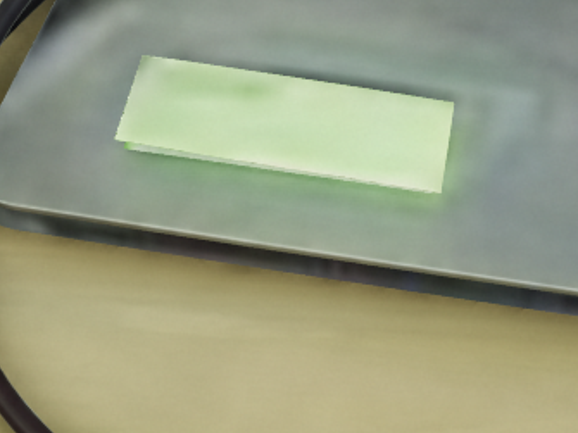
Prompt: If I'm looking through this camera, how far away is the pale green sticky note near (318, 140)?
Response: 33.8 centimeters

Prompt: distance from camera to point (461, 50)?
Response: 36.4 centimeters

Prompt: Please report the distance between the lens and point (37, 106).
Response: 35.1 centimeters

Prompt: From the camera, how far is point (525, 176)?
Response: 33.6 centimeters

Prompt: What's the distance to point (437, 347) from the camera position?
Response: 31.6 centimeters

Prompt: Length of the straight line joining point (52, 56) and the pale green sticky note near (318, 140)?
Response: 6.6 centimeters

